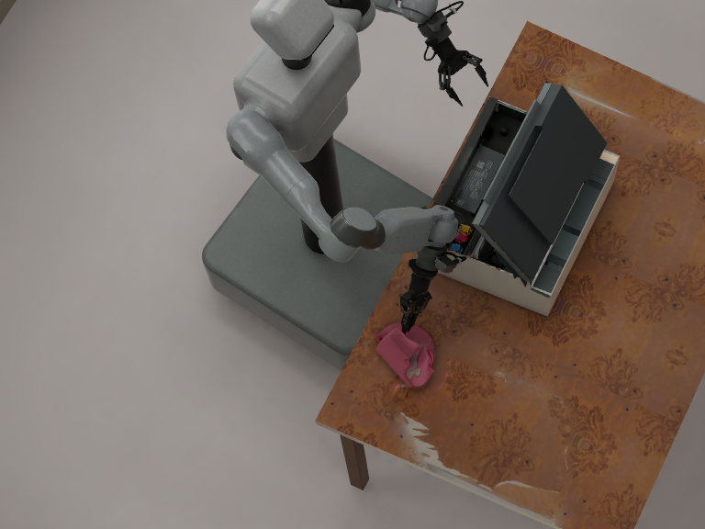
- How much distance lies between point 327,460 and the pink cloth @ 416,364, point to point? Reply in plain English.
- The pink cloth @ 416,364 lies at a distance from point 327,460 of about 0.83 meters.
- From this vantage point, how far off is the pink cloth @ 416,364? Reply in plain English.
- The pink cloth @ 416,364 sits 4.31 meters from the camera.
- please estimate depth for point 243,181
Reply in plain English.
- The camera is separated from point 243,181 by 5.40 meters.
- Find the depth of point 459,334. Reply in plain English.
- As far as I can tell, point 459,334 is 4.38 meters from the camera.
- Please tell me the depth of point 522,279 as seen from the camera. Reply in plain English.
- The estimated depth of point 522,279 from the camera is 4.21 meters.
